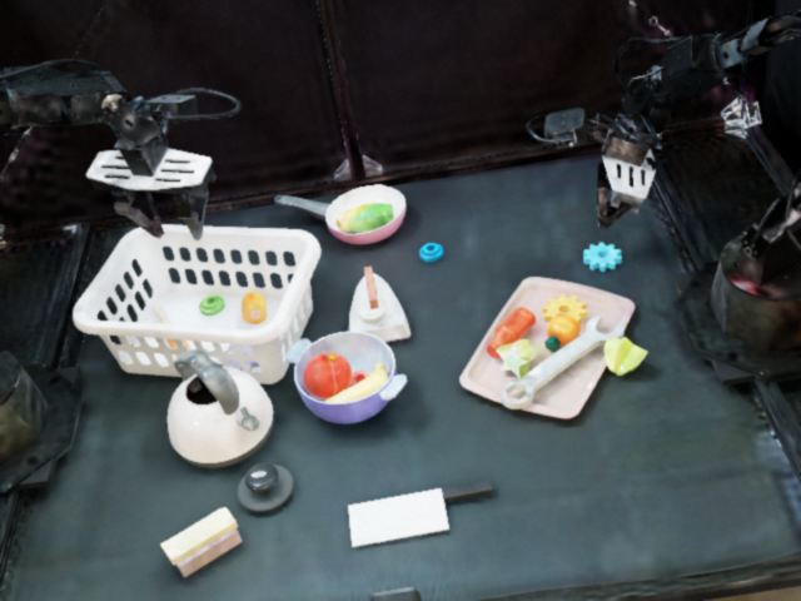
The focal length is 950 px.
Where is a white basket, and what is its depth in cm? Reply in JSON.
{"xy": [274, 331], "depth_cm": 108.2}
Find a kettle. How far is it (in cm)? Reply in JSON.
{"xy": [229, 400], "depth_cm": 103.9}
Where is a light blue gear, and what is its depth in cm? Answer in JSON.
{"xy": [601, 251], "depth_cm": 126.5}
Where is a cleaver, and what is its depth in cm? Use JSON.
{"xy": [378, 518], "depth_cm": 99.0}
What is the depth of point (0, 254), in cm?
146.1
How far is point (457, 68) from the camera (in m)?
1.370
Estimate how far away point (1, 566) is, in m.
1.009
